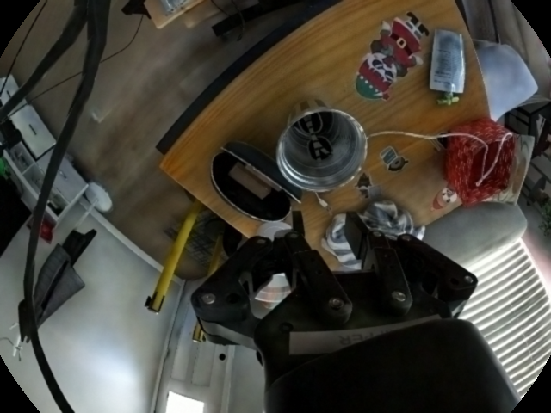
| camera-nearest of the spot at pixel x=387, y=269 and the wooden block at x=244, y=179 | spot at pixel x=387, y=269 |
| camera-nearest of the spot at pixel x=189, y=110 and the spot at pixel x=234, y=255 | spot at pixel x=234, y=255 |
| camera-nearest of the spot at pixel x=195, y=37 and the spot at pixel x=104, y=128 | spot at pixel x=195, y=37 |
